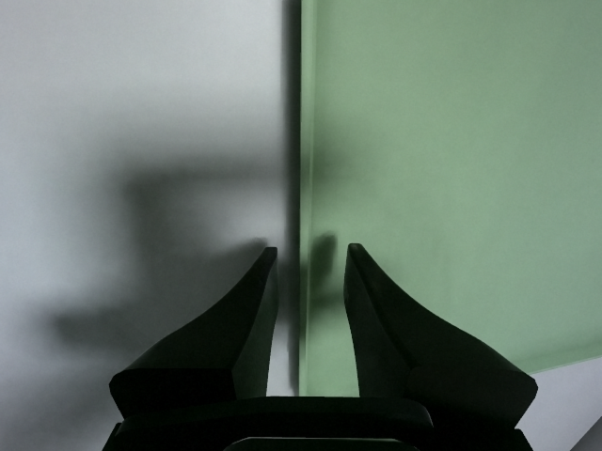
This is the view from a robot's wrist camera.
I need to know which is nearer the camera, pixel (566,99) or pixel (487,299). Looks like pixel (566,99).
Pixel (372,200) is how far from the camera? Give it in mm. 132 mm or so.
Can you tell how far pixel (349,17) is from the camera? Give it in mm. It's roughly 96 mm from the lens.
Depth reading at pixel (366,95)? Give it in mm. I'd say 110 mm.
